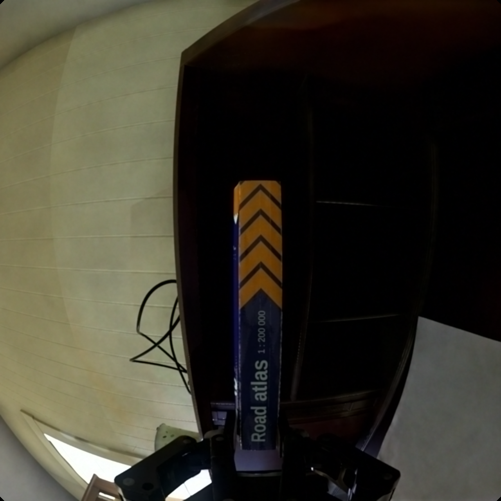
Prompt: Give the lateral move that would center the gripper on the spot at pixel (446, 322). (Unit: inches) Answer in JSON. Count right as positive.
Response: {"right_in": 7.2}

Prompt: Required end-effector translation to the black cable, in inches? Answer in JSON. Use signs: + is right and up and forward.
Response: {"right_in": -4.7, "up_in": 1.1, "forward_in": 3.7}

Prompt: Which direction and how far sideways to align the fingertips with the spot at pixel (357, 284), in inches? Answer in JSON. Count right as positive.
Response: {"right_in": 5.9}

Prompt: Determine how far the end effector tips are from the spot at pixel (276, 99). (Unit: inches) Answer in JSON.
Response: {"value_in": 12.9}

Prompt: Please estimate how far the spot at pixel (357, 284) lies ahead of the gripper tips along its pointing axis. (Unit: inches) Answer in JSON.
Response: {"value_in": 6.1}

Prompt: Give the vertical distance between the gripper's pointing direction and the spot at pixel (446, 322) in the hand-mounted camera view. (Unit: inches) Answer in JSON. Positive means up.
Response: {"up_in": 2.5}

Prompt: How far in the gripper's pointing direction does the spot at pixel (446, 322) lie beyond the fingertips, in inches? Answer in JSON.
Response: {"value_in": 0.3}

